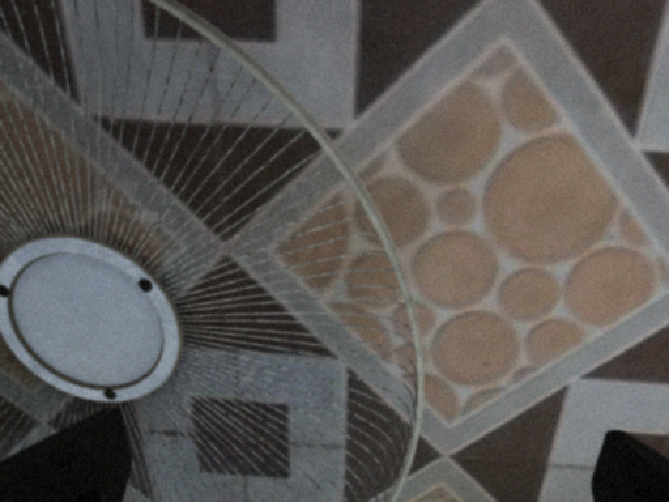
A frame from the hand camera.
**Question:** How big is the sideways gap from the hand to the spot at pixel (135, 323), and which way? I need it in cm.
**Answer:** 15.6 cm left

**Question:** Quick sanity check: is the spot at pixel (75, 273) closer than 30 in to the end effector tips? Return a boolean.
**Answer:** true

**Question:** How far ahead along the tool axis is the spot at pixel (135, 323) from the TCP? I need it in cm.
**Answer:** ~25.9 cm

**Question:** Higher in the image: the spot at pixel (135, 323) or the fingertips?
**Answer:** the spot at pixel (135, 323)

